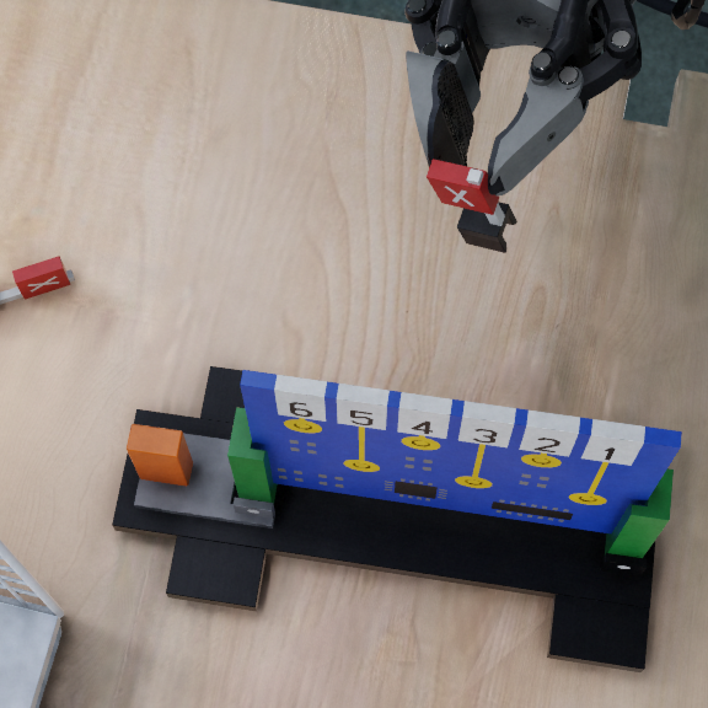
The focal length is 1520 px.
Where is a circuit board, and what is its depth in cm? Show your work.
Position in the image: (611, 457)
Endpoints: (248, 426), (657, 484)
Span in pixels = √((657 − 248)² + (484 − 426)²) = 413 px
True span ≈ 18.0 cm
Depth = focal length × true span / span in pixels = 1520 × 18.0 / 413 = 66.2 cm
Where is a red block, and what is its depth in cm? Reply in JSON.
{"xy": [464, 193], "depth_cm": 59.2}
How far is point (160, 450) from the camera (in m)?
0.733
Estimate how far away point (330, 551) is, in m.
0.765
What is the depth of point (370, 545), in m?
0.765
